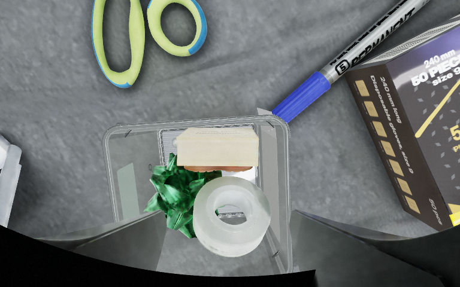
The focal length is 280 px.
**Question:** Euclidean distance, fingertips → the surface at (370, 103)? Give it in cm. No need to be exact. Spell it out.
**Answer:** Fourteen centimetres.

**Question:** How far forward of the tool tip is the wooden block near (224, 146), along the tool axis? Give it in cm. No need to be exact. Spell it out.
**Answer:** Five centimetres.

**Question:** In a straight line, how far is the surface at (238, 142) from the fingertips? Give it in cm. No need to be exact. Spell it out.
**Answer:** Five centimetres.

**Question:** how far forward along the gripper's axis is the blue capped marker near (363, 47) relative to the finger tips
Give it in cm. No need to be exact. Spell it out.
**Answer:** Twelve centimetres.

